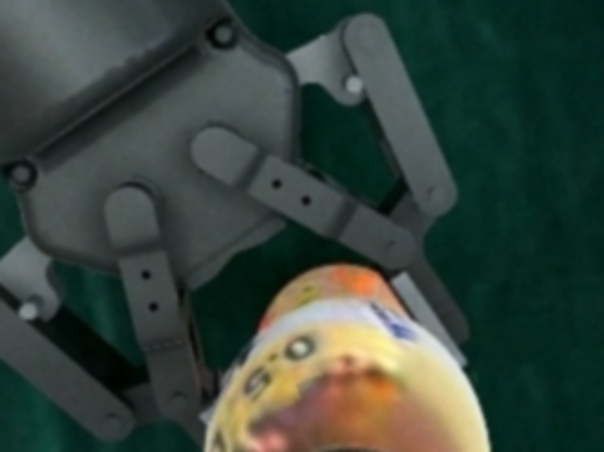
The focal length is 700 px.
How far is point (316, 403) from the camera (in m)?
0.135
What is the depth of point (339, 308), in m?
0.164
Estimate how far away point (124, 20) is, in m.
0.155
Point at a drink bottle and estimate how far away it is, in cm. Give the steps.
Location: (375, 389)
Endpoints: (206, 431), (482, 414)
Span in the image = √((482 − 206)² + (431 − 414)²) = 277 px
Actual span ≈ 5.9 cm
Distance from the camera = focal length × actual span ÷ span in the image = 700 × 5.9 ÷ 277 = 14.9 cm
